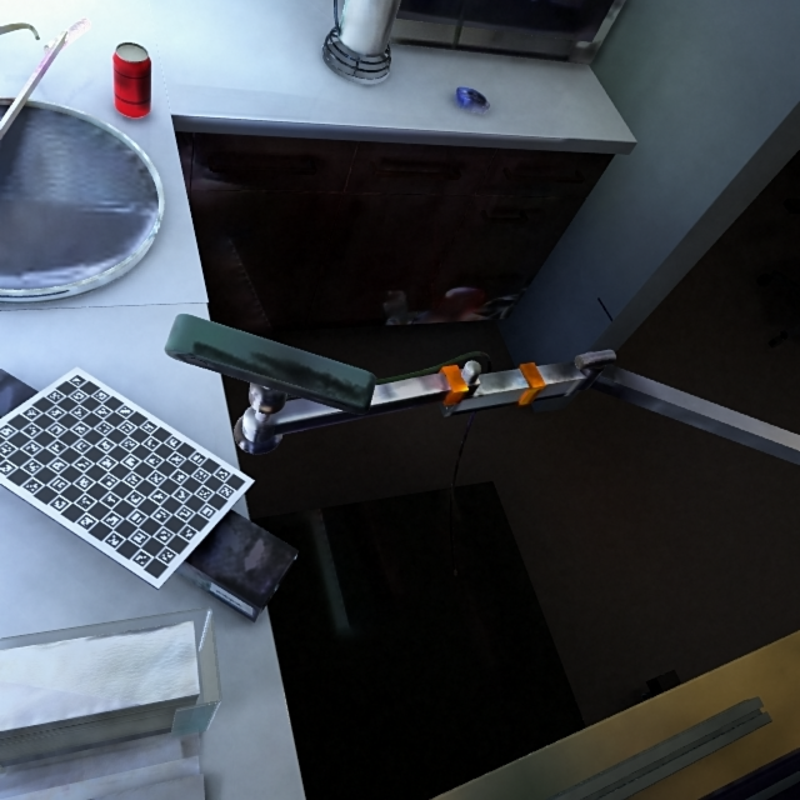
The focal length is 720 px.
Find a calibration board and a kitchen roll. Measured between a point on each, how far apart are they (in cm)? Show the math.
Calibration board: pixel (95, 460), depth: about 90.7 cm
Kitchen roll: pixel (376, 21), depth: about 154.8 cm
Offset across the image: about 95.4 cm
Depth offset = 154.8 - 90.7 = 64.1 cm
Distance = sqrt(offset across the image^2 + depth offset^2) = sqrt(95.4^2 + 64.1^2) = 114.9 cm
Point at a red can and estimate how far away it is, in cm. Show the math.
Location: (125, 81)
Edges: (114, 80), (151, 80)
Size in pixels = 151 - 114 = 37 px
True size: about 6.5 cm
Depth = focal length * true size / size in pixels = 720 * 6.5 / 37 = 126.5 cm
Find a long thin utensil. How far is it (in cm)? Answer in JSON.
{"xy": [69, 33], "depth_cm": 134.2}
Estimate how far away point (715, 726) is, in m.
1.076
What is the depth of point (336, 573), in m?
1.906
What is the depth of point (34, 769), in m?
0.782
